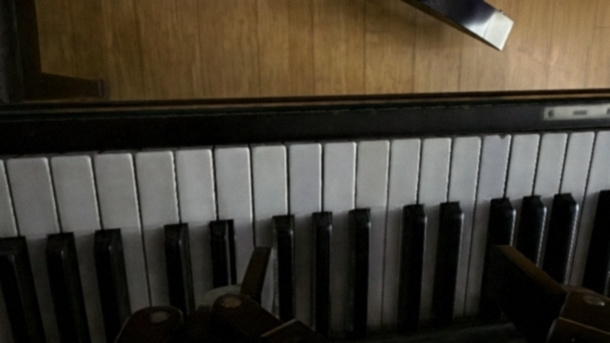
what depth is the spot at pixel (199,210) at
9.9 inches
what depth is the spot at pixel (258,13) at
37.1 inches
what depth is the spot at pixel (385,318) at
11.8 inches
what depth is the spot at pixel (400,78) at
41.0 inches
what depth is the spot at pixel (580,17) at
43.6 inches
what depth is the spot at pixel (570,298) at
4.3 inches
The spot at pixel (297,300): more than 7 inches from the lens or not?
yes
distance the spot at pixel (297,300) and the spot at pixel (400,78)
34.4 inches
